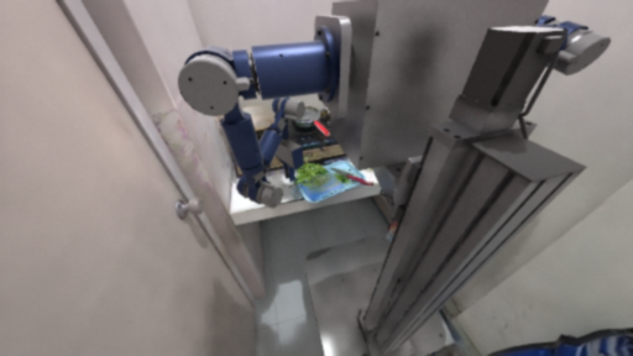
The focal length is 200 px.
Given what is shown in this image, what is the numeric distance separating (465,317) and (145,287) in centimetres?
137.9

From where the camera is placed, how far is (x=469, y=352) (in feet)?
3.499

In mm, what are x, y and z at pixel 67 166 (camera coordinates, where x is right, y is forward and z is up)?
(-376, 308, 18)

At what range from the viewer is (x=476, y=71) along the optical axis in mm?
261

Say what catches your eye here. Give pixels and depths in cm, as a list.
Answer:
- blue cutting board [312, 190]: 87.9 cm
- red handled strainer [310, 114]: 111.3 cm

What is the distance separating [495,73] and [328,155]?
79.5 centimetres

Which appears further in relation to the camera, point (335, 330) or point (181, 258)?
point (335, 330)

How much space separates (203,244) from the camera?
725 mm

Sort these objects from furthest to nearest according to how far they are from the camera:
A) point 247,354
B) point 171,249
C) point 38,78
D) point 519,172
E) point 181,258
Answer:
point 247,354 → point 181,258 → point 171,249 → point 38,78 → point 519,172

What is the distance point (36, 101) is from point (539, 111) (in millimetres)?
1166

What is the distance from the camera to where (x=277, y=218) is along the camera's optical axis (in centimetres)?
181.7

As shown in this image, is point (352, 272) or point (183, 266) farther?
point (352, 272)

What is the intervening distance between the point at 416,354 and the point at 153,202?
3.476 ft

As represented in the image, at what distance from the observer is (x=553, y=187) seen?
0.239 metres

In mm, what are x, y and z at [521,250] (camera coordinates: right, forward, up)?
(785, 783, -277)

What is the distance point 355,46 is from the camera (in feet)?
1.064

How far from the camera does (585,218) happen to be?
563mm

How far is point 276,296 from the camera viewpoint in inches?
52.25
